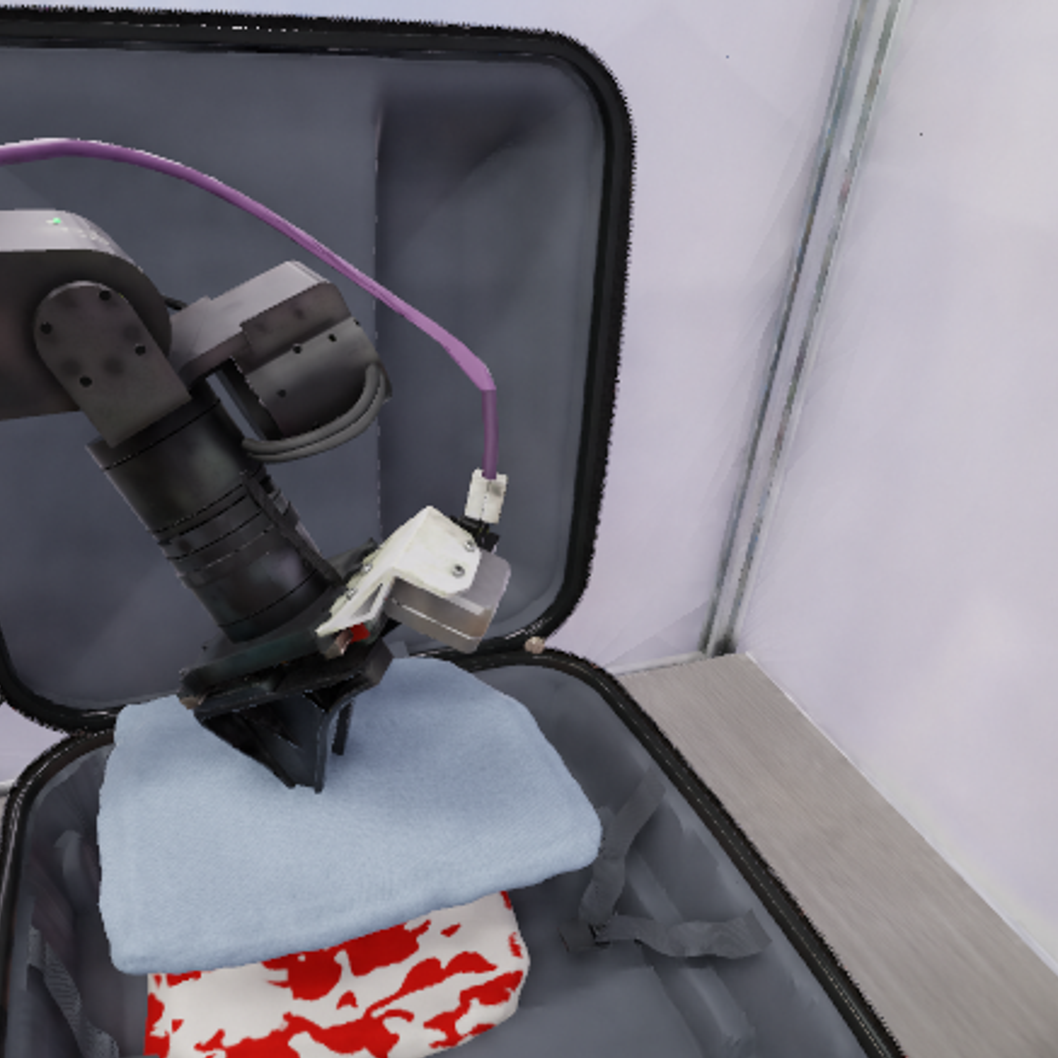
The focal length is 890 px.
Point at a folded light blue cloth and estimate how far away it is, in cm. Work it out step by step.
Location: (260, 855)
Edges: (99, 848), (568, 772)
Span in the image = sqrt((568 - 99)^2 + (848 - 772)^2) = 475 px
True span: about 24.7 cm
Depth = focal length * true span / span in the image = 890 * 24.7 / 475 = 46.3 cm
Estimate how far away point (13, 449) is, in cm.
50.8
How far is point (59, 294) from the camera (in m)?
0.291
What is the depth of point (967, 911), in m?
0.638
